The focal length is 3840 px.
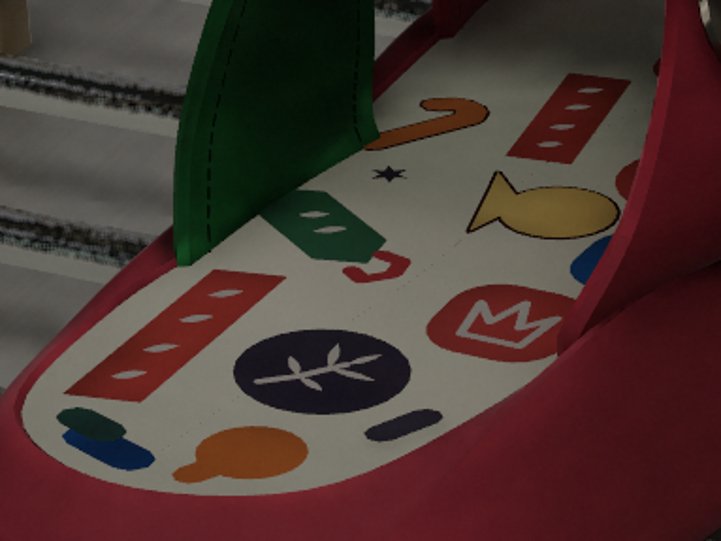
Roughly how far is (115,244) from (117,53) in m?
0.154

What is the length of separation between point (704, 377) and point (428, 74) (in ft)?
0.328

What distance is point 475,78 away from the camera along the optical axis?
63.5 centimetres

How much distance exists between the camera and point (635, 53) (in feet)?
2.113

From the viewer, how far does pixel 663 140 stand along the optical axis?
1.788 ft

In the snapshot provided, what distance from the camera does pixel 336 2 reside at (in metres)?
0.619

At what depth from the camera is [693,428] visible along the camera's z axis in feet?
1.821

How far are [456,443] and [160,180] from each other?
24.8 centimetres

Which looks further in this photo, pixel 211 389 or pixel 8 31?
pixel 8 31

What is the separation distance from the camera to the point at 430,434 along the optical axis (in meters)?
0.522

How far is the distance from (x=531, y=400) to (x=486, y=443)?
11 millimetres

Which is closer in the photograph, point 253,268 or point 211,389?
point 211,389

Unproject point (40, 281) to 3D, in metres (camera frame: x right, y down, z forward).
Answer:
(-0.060, 0.002, 0.720)

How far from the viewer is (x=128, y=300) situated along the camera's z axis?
56.1 cm

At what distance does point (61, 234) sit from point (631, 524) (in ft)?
0.537

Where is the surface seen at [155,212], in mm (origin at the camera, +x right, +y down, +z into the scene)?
(-40, -11, 745)

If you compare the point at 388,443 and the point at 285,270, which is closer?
the point at 388,443

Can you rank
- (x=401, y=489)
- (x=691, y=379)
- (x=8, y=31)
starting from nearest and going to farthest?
(x=401, y=489)
(x=691, y=379)
(x=8, y=31)

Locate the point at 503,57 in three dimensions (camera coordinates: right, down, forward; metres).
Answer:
(0.024, -0.036, 0.643)

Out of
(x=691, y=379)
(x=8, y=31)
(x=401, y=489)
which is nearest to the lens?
(x=401, y=489)

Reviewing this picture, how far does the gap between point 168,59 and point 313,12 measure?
0.201m

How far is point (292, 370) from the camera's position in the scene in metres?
0.540

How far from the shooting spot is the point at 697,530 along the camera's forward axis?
1.827ft
